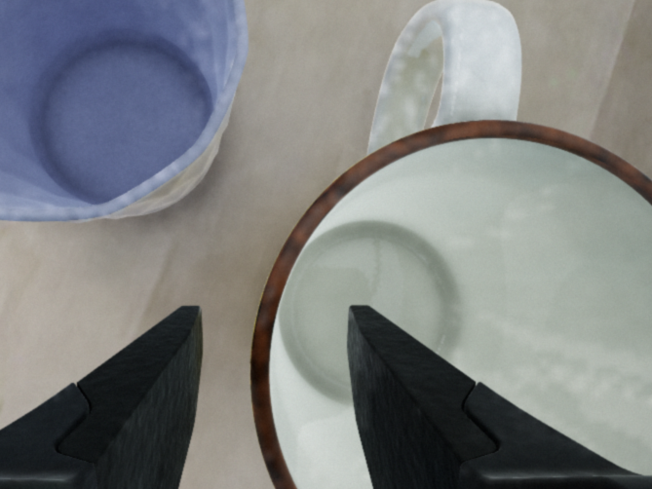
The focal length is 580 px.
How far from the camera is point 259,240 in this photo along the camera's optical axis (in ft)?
0.732

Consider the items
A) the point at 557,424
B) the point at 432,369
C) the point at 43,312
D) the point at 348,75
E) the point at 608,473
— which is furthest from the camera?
the point at 348,75

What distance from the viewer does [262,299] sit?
0.106 m

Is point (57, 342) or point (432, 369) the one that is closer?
point (432, 369)

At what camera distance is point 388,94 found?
0.177 meters

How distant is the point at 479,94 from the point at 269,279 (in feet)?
0.194

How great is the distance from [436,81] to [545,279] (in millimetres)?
65

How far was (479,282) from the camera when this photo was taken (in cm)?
20.5

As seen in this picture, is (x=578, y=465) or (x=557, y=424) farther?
(x=557, y=424)

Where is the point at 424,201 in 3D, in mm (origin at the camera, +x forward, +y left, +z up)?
(177, -29, 13)

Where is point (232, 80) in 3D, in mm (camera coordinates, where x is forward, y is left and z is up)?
(122, 20, 35)

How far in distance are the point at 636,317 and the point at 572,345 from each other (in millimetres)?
25

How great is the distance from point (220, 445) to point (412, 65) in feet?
0.495

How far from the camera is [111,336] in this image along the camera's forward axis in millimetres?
214

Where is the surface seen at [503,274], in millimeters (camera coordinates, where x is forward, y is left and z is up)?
(189, -55, -9)

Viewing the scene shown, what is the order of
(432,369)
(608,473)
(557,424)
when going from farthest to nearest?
(557,424), (432,369), (608,473)

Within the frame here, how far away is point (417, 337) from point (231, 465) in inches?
3.30

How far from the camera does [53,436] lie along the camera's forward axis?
0.062 metres

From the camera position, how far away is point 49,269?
0.689ft

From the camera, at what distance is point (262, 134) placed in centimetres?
22.4

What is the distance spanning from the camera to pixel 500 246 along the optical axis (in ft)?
0.593

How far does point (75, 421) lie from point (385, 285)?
16.6 cm
